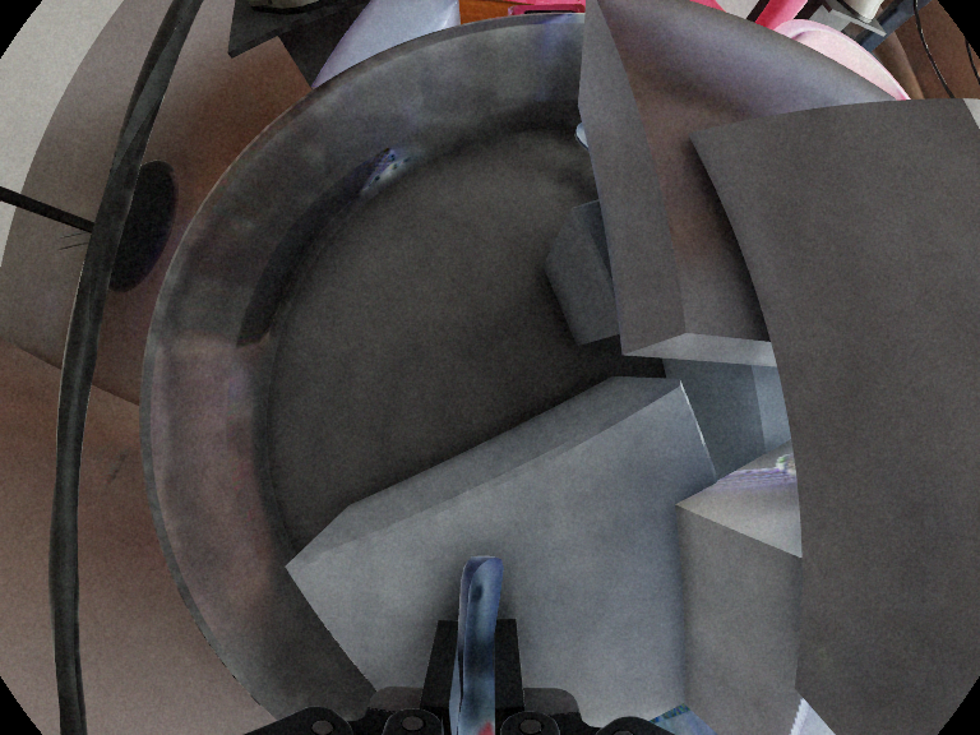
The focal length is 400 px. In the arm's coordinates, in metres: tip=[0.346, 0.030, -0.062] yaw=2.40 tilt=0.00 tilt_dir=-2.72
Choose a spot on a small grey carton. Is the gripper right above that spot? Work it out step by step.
Small grey carton: at (582, 274)
Where the gripper would land: (478, 635)
Offset right in the picture ≈ 0.034 m
Offset up in the picture ≈ 0.117 m
Picture right, in the arm's axes = (cos(yaw), sin(yaw)) = (cos(2.40), sin(2.40)) = (-0.737, 0.675)
Picture up, in the arm's axes = (-sin(yaw), cos(yaw)) = (-0.675, -0.737)
Move = offset right × picture right + offset up × picture up = 0.034 × (-0.737, 0.675) + 0.117 × (-0.675, -0.737) = (-0.104, -0.063) m
New position = tip + move = (0.346, 0.030) + (-0.104, -0.063) = (0.242, -0.033) m
Distance to move = √((-0.104)² + (-0.063)²) = 0.122 m
Lined up (within 0.02 m)? 0.122 ≥ 0.02, so no
